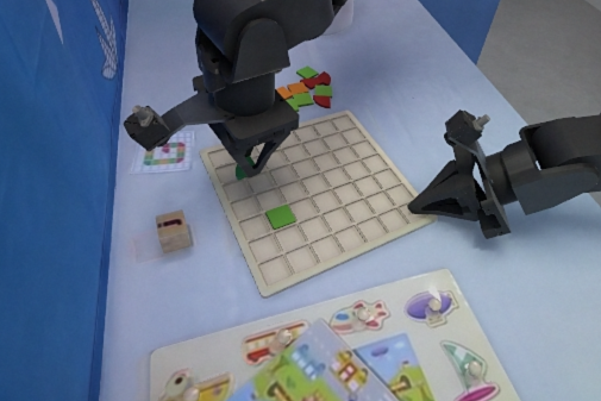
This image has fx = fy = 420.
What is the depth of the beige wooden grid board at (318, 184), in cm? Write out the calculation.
Physical span ≈ 22.0 cm
Opposite edges: (229, 225), (386, 154)
Apparent span = √((386 − 229)² + (225 − 154)²) = 172 px
Depth = focal length × physical span / apparent span = 420 × 22.0 / 172 = 53.7 cm
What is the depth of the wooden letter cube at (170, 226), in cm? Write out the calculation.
Physical span ≈ 3.8 cm
Opposite edges: (167, 213), (177, 249)
Apparent span = √((177 − 167)² + (249 − 213)²) = 37 px
Depth = focal length × physical span / apparent span = 420 × 3.8 / 37 = 43.1 cm
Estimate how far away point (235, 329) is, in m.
0.383
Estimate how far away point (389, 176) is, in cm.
54.8
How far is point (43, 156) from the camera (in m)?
0.279
